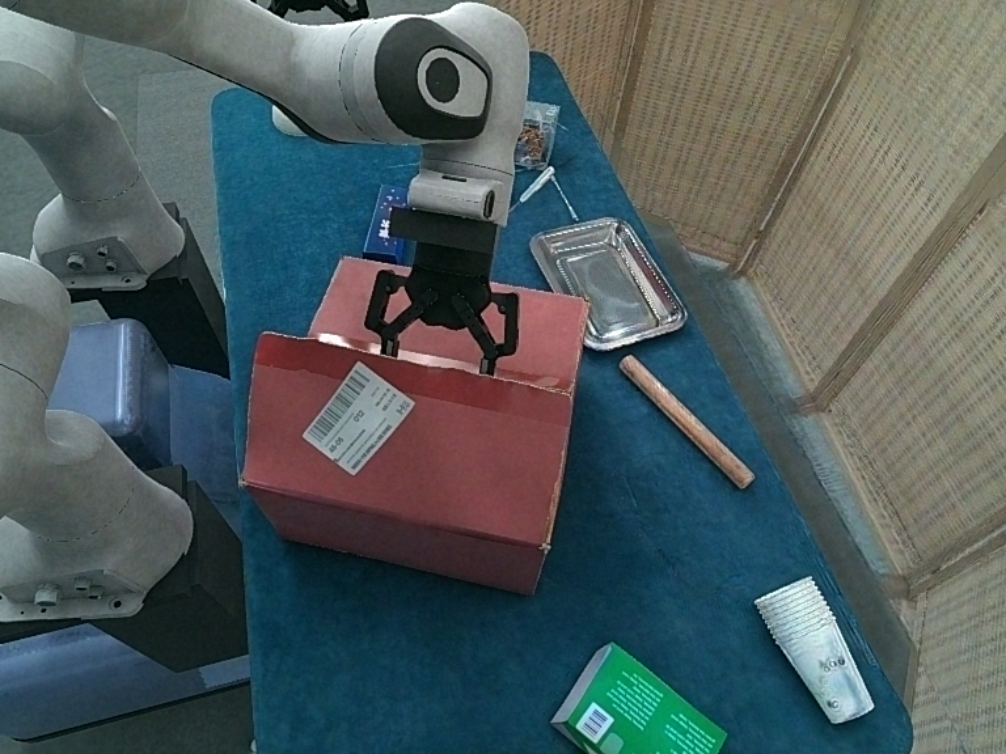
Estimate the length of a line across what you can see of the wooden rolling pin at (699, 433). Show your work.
Physical size ≈ 24.4 cm
Opposite edges: (624, 358), (749, 483)
Size in the image = √((749 - 624)² + (483 - 358)²) = 177 px
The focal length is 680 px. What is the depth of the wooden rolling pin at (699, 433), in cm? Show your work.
Distance = focal length · physical size / size in the image = 680 · 24.4 / 177 = 93.7 cm
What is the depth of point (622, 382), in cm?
100.9
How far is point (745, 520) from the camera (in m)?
0.90
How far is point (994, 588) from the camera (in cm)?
127.6
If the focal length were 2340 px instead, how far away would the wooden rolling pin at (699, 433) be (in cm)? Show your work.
Distance = focal length · physical size / size in the image = 2340 · 24.4 / 177 = 322.6 cm
